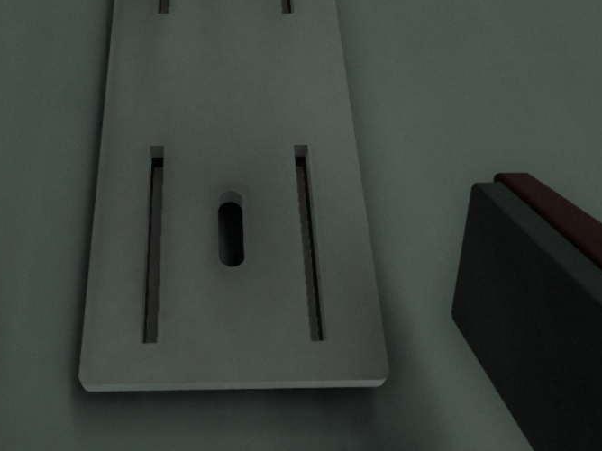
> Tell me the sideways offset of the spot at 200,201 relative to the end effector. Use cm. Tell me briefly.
Should be 0.2 centimeters left.
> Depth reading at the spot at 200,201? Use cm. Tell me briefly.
Around 9.9 centimeters.
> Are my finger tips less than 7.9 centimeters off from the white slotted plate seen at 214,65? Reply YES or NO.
YES.
